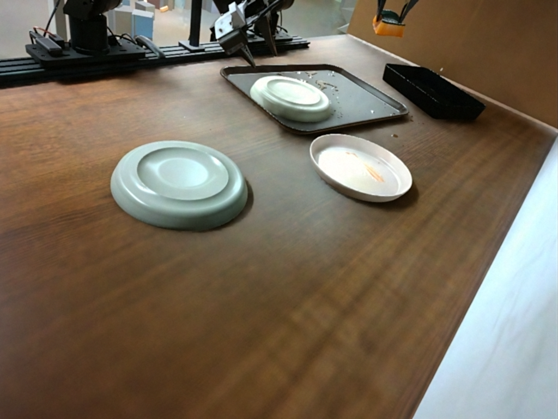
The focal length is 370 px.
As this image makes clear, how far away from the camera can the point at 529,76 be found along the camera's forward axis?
1143mm

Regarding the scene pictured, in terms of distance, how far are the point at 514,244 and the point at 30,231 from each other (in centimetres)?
58.7

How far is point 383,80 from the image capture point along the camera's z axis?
1.111m

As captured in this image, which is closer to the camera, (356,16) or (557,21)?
(557,21)

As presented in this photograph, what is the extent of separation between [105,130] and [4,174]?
16.1 cm

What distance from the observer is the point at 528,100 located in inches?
45.79

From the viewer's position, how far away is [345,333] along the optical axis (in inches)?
15.69

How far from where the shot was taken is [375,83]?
42.40 inches

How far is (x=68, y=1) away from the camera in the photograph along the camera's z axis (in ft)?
2.019

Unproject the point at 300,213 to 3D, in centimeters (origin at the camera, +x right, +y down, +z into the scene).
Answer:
(3.1, 0.5, 53.8)

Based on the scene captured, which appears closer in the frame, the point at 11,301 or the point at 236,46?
the point at 11,301

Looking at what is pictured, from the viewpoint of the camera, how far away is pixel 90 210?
0.445 metres

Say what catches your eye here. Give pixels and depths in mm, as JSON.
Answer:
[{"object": "black tray", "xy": [412, 84], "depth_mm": 1006}, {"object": "light grey plate", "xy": [182, 184], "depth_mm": 487}, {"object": "dark brown tray", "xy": [341, 87], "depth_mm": 974}, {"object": "pinkish white plate", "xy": [358, 172], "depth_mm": 658}]

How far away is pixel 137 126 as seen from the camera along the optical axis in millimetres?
607

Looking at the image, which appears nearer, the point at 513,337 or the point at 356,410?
the point at 513,337

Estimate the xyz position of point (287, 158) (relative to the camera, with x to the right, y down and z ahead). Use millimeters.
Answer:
(16, -88, 644)

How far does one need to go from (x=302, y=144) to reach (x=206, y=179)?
0.250 m
